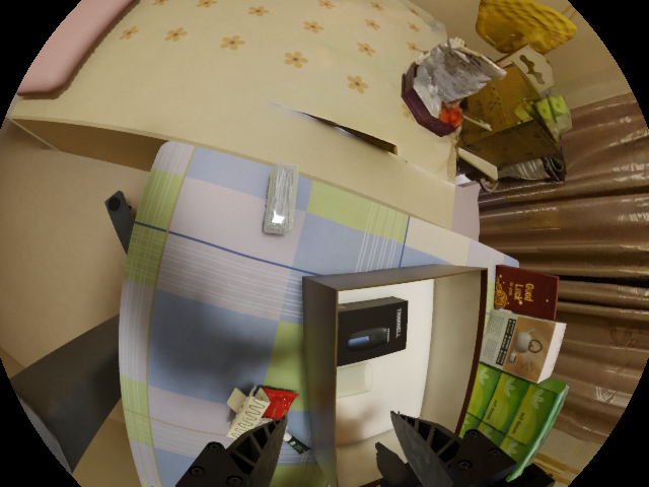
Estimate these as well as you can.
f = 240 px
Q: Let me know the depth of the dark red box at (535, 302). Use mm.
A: 348mm
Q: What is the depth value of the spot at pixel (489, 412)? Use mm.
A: 351mm
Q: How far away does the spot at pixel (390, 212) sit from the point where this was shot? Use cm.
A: 36.6cm
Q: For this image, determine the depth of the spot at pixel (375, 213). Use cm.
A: 35.7cm
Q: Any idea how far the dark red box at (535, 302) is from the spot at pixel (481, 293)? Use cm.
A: 22.6cm
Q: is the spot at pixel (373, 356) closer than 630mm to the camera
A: yes
